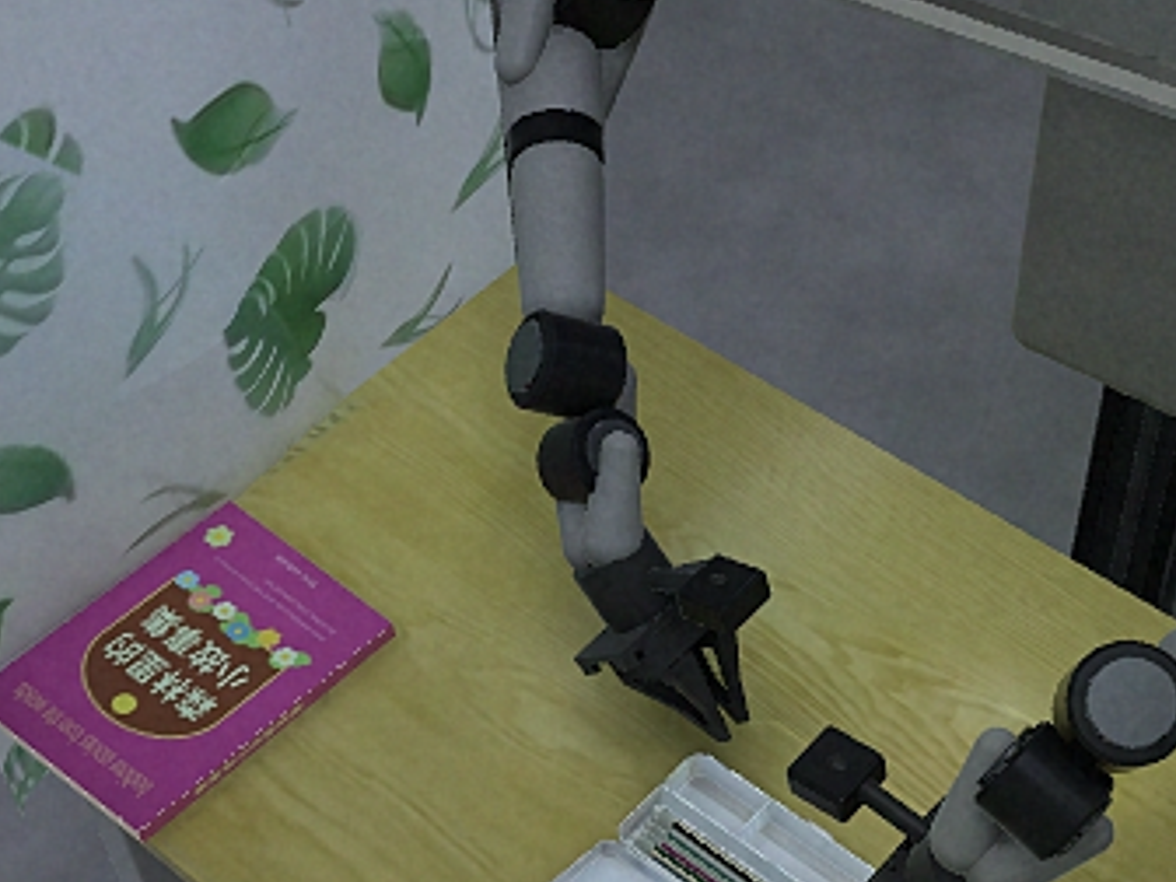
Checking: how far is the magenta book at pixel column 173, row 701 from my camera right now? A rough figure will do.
1.4 m.
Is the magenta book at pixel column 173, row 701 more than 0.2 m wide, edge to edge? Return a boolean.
True
